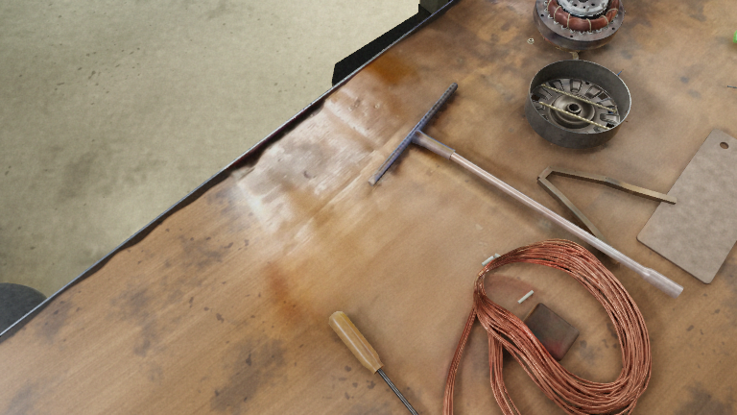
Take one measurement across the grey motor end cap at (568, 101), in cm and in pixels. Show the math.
Physical size: about 14.4 cm
Edges: (528, 90), (625, 118)
Size in the image = sqrt((625 - 528)^2 + (118 - 90)^2) = 101 px
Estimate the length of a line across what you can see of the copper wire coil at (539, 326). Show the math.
Physical size: about 21.1 cm
Edges: (464, 326), (646, 326)
Size in the image = 646 - 464 = 182 px
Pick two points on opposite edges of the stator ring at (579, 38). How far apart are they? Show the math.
Physical size: about 11.9 cm
Edges: (538, 29), (618, 29)
Size in the image = 618 - 538 = 80 px
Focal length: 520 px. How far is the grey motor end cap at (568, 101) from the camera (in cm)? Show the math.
Depth = focal length * physical size / size in the image = 520 * 14.4 / 101 = 74.1 cm
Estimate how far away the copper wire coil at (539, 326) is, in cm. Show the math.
Depth = focal length * physical size / size in the image = 520 * 21.1 / 182 = 60.3 cm
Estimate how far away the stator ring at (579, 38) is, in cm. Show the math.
Depth = focal length * physical size / size in the image = 520 * 11.9 / 80 = 77.3 cm
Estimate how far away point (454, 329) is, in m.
0.635
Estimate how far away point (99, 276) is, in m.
0.689
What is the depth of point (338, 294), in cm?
66.3
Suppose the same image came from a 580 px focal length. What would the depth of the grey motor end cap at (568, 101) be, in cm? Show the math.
Depth = focal length * physical size / size in the image = 580 * 14.4 / 101 = 82.7 cm
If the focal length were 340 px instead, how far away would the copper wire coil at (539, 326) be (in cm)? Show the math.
Depth = focal length * physical size / size in the image = 340 * 21.1 / 182 = 39.4 cm
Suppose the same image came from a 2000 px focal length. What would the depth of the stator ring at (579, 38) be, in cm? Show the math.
Depth = focal length * physical size / size in the image = 2000 * 11.9 / 80 = 297.5 cm
